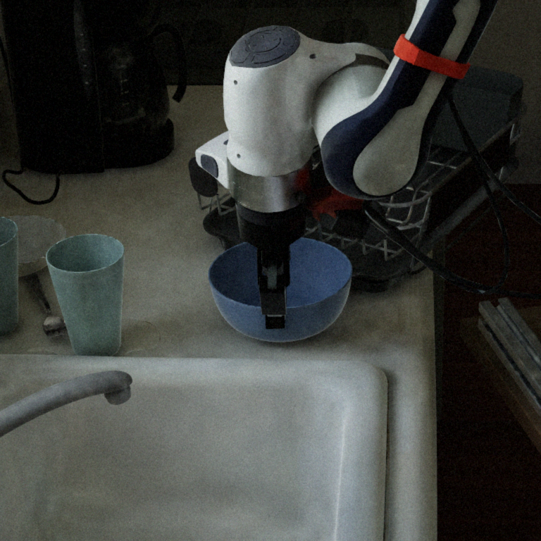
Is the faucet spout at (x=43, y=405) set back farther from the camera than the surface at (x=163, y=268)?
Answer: No
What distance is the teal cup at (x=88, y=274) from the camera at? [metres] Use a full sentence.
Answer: The camera is separated from the teal cup at (x=88, y=274) by 1.54 m.
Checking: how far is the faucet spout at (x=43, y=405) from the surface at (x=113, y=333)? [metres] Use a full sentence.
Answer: The Euclidean distance from the faucet spout at (x=43, y=405) to the surface at (x=113, y=333) measures 0.32 m.
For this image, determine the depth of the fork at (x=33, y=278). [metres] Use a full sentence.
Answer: Measured from the camera, the fork at (x=33, y=278) is 1.77 m away.
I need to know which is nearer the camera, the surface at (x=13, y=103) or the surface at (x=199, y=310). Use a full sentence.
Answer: From the camera's viewpoint, the closer of the surface at (x=13, y=103) and the surface at (x=199, y=310) is the surface at (x=199, y=310).
